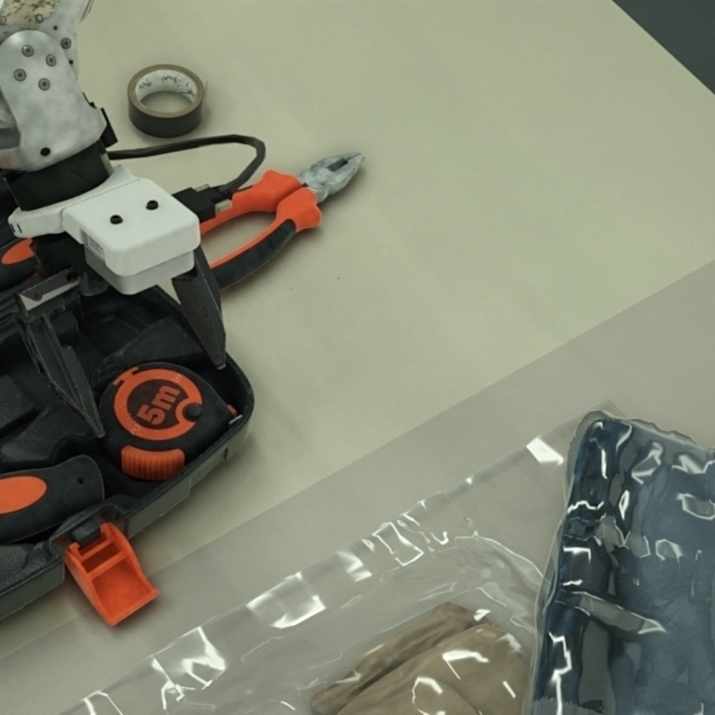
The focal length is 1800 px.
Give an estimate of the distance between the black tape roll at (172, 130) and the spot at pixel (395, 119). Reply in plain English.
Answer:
Straight-line distance, the black tape roll at (172, 130) to the spot at pixel (395, 119): 141 millimeters.
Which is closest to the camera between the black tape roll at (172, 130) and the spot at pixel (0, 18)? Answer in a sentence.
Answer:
Between the black tape roll at (172, 130) and the spot at pixel (0, 18), the one that comes first in depth is the spot at pixel (0, 18).
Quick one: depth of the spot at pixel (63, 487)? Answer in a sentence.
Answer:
Measured from the camera, the spot at pixel (63, 487) is 907 millimeters away.
